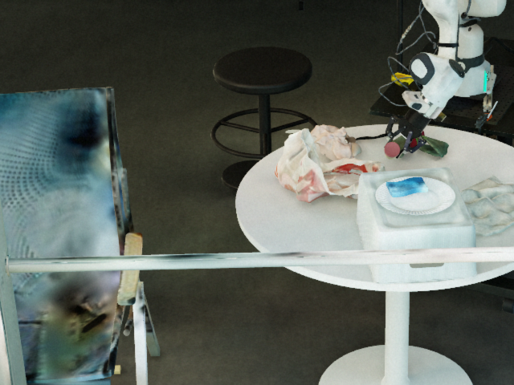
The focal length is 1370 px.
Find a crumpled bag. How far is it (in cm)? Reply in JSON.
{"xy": [340, 147], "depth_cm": 441.5}
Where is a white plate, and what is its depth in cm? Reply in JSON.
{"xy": [421, 202], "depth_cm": 389.2}
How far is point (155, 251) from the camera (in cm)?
545.5
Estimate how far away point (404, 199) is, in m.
3.911
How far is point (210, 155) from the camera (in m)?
6.169
